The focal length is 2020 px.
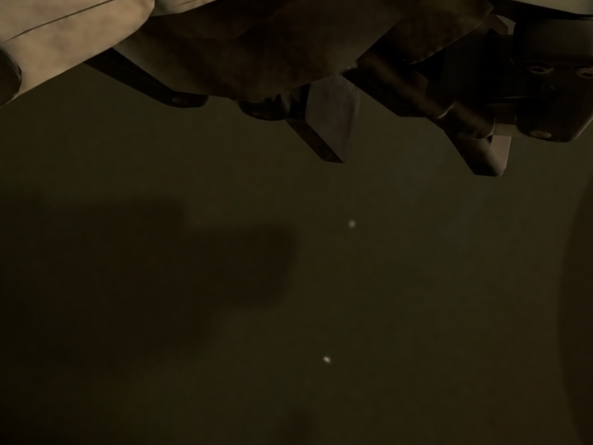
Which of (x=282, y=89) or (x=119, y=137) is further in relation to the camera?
(x=119, y=137)

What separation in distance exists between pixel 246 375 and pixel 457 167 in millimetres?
86

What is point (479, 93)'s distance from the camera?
44.2cm

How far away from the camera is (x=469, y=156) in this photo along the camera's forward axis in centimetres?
47.5

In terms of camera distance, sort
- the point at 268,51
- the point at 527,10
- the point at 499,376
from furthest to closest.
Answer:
the point at 499,376 → the point at 527,10 → the point at 268,51

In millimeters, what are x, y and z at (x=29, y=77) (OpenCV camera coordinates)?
(-42, -23, 319)

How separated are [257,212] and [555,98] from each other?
18.9 cm

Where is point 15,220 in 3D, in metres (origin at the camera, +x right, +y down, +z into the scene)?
(-0.082, -0.001, 0.591)

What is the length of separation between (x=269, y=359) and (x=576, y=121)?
18.0 cm

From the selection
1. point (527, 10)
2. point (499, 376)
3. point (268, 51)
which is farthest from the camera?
point (499, 376)

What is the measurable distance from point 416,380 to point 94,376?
93 mm

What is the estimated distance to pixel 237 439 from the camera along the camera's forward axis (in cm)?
57.6

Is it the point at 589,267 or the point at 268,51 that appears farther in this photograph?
the point at 589,267

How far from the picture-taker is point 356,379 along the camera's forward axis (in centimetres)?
57.7

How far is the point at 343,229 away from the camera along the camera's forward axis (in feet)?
1.919

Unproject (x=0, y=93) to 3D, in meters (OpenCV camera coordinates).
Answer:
(-0.046, -0.020, 0.317)

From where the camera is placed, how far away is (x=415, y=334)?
1.898 feet

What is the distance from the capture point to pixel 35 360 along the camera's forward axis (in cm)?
58.4

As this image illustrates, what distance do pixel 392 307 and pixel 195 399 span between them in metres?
0.062

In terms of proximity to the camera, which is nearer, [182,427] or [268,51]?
[268,51]

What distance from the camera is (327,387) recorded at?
577mm

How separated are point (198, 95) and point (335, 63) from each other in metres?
0.102

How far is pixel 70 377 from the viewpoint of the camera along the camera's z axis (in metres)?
0.582
